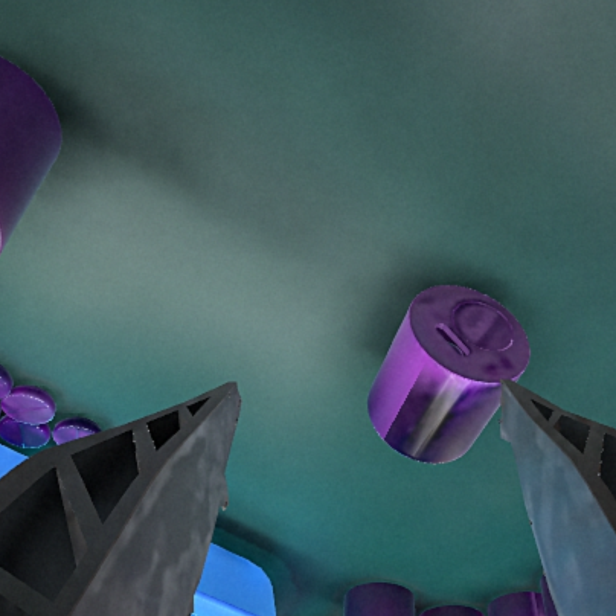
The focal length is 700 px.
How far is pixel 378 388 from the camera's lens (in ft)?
0.51

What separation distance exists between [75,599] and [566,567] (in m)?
0.05

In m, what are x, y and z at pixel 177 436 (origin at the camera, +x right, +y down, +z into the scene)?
(-0.016, 0.017, 0.092)

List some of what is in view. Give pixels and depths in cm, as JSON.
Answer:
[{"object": "purple cap", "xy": [450, 406], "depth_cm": 14.2}]

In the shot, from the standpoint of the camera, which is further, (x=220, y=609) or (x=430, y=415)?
(x=220, y=609)

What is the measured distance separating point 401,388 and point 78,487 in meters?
0.08

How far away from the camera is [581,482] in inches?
2.99

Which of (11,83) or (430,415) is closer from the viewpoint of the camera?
(11,83)

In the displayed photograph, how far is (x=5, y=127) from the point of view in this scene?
119 millimetres

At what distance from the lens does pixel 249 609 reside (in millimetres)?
236

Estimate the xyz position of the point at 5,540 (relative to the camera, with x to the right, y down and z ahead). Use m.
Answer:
(-0.032, 0.024, 0.077)

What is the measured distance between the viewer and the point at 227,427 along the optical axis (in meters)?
0.11

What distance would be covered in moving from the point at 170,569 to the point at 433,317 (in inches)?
3.10

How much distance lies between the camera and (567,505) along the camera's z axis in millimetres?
81

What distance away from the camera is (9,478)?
0.264ft

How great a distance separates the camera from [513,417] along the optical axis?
0.355 ft

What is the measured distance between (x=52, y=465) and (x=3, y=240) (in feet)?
0.15
